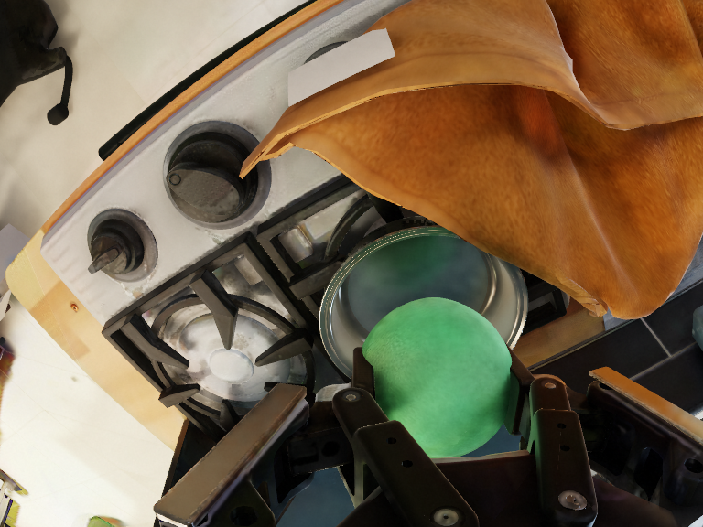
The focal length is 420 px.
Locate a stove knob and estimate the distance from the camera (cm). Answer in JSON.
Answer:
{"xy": [107, 248], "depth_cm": 21.0}

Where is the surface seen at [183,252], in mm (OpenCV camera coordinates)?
(-98, -7, 231)

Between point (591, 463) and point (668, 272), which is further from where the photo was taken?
point (668, 272)

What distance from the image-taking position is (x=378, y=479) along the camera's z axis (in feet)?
0.27

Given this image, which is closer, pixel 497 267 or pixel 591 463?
pixel 591 463

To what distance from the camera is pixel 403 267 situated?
20.9 cm

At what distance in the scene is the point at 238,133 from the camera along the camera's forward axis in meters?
0.19

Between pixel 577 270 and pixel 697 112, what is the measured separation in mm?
135

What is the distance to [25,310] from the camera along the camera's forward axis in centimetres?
99.1

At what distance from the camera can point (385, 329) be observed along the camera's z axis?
0.15m

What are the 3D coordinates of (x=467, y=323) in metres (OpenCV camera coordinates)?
(0.040, 0.021, 0.140)

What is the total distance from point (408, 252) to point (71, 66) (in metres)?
0.87

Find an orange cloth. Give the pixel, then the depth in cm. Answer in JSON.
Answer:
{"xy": [612, 100], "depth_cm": 16.4}

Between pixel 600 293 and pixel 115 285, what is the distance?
0.28 m

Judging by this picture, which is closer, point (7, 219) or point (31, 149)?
point (31, 149)

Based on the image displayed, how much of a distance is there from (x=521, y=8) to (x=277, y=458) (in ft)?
0.72

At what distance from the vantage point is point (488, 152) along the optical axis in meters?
0.16

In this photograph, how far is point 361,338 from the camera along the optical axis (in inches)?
9.00

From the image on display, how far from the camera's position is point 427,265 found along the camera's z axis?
8.21 inches
